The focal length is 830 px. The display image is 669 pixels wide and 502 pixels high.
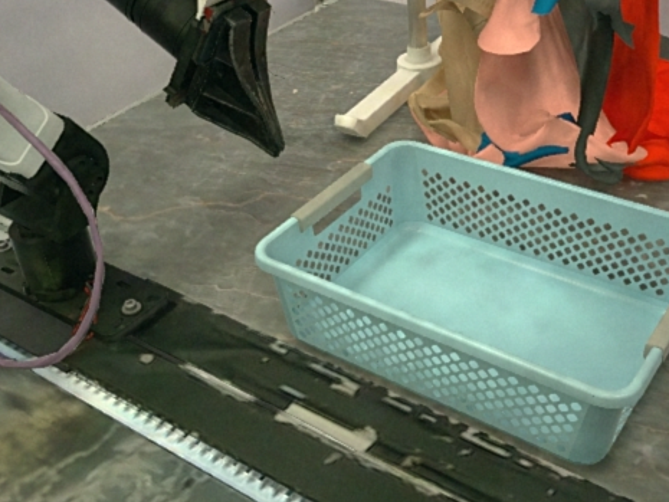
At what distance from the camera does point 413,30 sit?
40.47 inches

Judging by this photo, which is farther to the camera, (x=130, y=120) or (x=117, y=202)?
(x=130, y=120)

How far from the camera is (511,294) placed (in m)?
0.71

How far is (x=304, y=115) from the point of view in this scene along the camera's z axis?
1.01m

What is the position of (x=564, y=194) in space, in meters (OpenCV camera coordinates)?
(0.191, -0.046, 0.683)

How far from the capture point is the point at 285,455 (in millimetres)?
576

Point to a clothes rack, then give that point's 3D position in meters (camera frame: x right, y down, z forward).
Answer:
[410, 76], at (0.095, -0.215, 1.027)

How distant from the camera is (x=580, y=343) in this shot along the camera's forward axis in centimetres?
65.3

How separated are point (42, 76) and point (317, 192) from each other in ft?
1.35

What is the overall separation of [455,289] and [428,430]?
166 millimetres

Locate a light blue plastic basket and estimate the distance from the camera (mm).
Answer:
(590, 350), 646 mm

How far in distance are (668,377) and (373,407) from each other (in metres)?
0.22

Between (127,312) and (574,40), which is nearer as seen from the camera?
(127,312)

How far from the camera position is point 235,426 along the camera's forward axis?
1.974ft

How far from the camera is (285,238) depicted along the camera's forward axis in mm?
662

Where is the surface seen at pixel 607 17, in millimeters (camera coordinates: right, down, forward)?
(241, -205, 725)

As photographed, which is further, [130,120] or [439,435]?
[130,120]

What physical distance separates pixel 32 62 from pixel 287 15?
0.48m

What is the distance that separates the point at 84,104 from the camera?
1.11 meters
